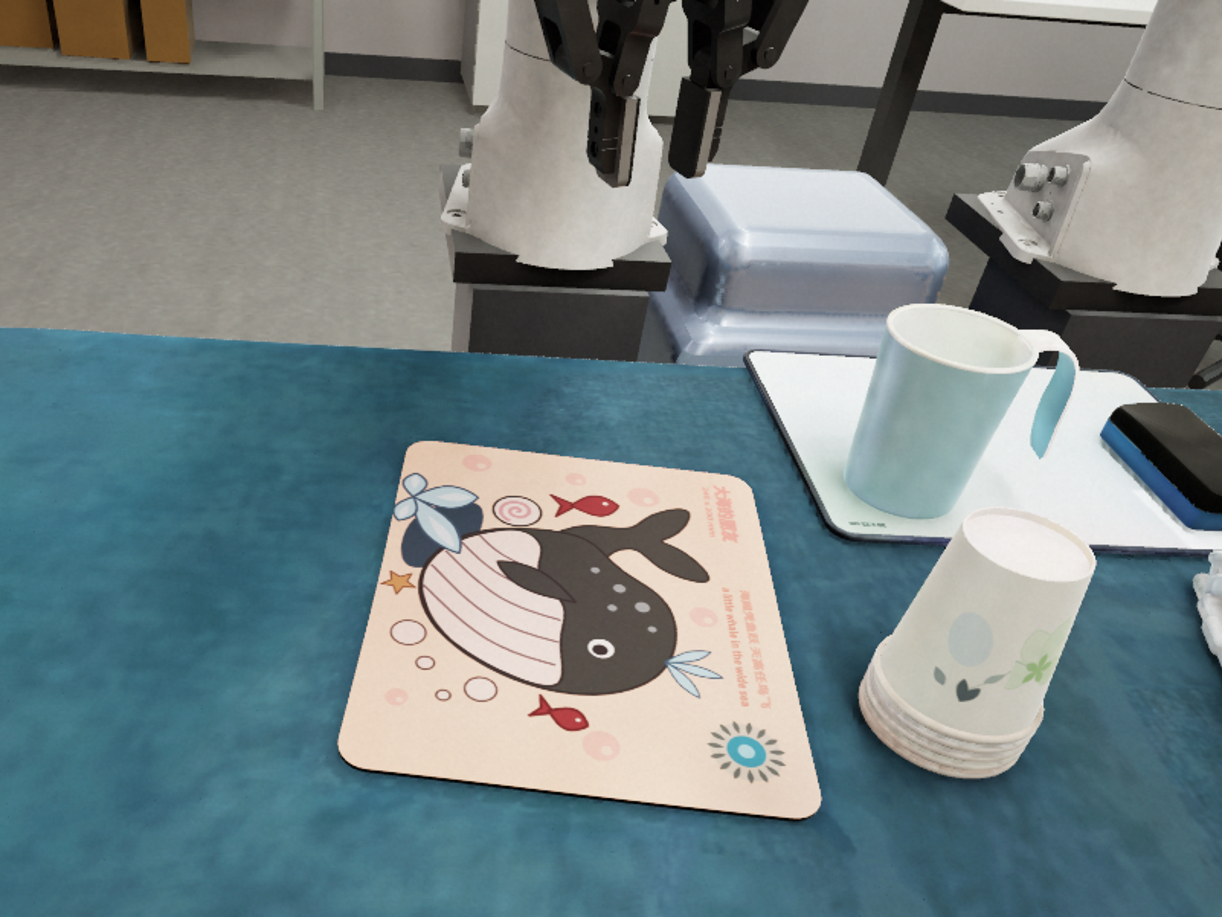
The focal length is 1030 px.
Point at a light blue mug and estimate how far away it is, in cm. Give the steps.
Pixel: (943, 353)
Edges: (934, 518), (991, 317)
Size in the image = √((991 - 934)² + (518 - 317)²) = 209 px
True size ≈ 11.4 cm
Distance = focal length · true size / size in the image = 1030 · 11.4 / 209 = 56.2 cm
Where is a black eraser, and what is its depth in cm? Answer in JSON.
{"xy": [1175, 435], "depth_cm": 63.8}
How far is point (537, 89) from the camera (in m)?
0.732
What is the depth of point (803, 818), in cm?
42.0
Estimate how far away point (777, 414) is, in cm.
67.0
